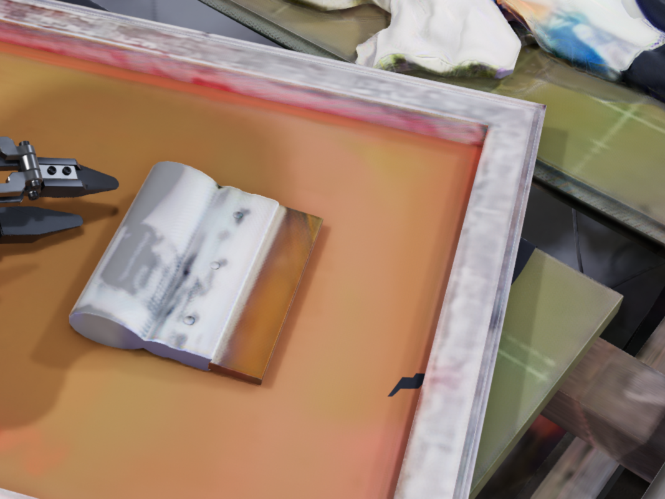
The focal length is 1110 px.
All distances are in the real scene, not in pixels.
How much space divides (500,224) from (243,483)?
0.263 m

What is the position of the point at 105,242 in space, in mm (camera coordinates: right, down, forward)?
(-157, -5, 769)

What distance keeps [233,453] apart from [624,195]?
374 millimetres

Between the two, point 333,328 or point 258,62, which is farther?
point 258,62

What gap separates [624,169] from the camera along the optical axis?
2.838ft

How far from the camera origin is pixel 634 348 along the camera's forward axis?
1472 millimetres

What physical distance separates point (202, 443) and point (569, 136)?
1.333 ft

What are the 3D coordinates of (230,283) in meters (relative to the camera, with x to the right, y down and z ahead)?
(-0.067, 0.022, 0.729)

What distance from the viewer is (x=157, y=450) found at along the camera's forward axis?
0.656 meters

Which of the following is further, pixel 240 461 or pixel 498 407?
pixel 498 407

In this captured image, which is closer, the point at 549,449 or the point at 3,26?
the point at 3,26

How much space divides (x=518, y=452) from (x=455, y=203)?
104.7 centimetres

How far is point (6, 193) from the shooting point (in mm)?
631

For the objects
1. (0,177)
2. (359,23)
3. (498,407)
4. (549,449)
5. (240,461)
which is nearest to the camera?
(240,461)

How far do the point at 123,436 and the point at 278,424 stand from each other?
3.66 inches

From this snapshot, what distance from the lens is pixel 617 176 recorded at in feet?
2.820

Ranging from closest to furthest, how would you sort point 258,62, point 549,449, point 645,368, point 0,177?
point 645,368 → point 0,177 → point 258,62 → point 549,449

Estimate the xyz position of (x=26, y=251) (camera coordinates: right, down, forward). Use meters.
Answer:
(-0.209, 0.001, 0.757)

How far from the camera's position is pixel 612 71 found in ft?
3.042

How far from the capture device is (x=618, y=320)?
1.990 m

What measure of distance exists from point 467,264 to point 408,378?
93 mm

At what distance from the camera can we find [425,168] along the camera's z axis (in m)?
0.844

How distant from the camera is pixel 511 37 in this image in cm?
92.0
